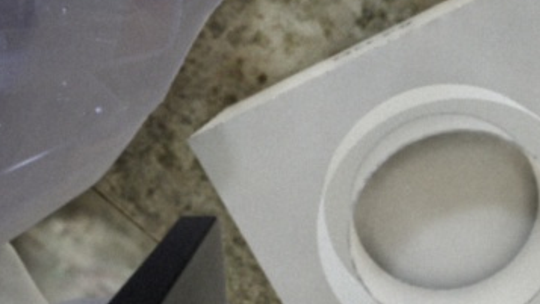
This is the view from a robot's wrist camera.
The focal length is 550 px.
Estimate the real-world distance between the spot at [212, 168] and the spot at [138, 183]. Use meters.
0.09 m
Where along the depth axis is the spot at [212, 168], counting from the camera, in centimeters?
22 cm
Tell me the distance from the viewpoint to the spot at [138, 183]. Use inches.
12 in
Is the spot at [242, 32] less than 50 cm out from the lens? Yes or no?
Yes
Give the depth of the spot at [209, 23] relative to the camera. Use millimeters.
275 mm
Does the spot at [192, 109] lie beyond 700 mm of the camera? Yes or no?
No
